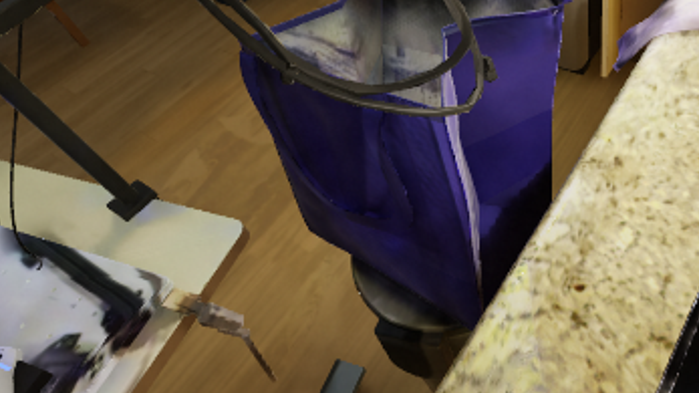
Is the camera more than 300 millimeters away from the spot at pixel (579,178)? Yes or no? Yes.
What distance is the spot at pixel (448,212) from the camera at in millimeters? Reply in plain English. Seen from the camera, the spot at pixel (448,212) lies at a depth of 583 millimeters.
Taking depth into account, what's the distance between the spot at pixel (363,343) and the spot at pixel (385,23) in millimeters? Reply in plain English. As the crow flies, the spot at pixel (363,343) to the spot at pixel (385,23) is 951 millimeters.
Judging by depth only, is the spot at pixel (305,148) nearer to the viewer than the spot at pixel (363,343)? Yes or no? Yes.
camera to the spot at pixel (331,154) distance pls
I need it in millimeters. Reply in plain English. From the lens, the spot at pixel (331,154) is about 664 millimeters away.
From the camera, how far is the spot at pixel (420,61) in millimeters? Reply in plain English. The spot at pixel (420,61) sits 814 millimeters from the camera.
